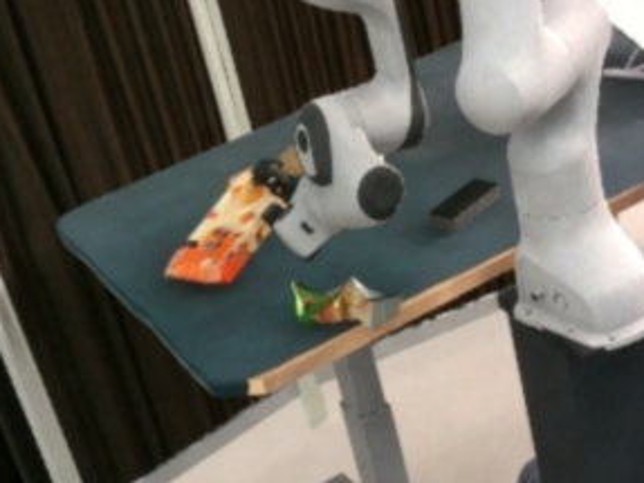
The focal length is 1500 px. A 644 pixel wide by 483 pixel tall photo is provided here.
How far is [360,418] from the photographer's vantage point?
8.278 ft

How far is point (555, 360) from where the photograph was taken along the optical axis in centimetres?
196.0

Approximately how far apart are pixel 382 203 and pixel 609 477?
0.50 meters

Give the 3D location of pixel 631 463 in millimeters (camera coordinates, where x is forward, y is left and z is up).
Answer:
(2046, -423, -303)

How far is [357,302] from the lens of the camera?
2037 mm

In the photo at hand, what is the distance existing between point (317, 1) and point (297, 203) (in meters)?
0.30

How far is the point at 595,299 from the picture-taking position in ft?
6.07

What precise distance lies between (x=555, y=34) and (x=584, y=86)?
0.09m

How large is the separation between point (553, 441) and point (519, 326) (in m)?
0.18

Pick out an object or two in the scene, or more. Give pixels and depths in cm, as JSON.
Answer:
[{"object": "black block", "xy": [485, 196], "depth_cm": 224.9}]

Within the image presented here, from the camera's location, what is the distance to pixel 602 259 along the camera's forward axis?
6.125 feet

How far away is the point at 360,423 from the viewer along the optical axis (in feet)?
8.29

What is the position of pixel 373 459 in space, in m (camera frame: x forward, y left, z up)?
(2.557, -0.088, -0.371)

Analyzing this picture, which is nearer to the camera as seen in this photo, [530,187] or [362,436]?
[530,187]

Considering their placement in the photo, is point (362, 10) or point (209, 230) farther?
point (209, 230)

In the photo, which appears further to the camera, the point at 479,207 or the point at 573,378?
the point at 479,207

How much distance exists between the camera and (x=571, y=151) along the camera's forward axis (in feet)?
6.03

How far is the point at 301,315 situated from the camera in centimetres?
208.8
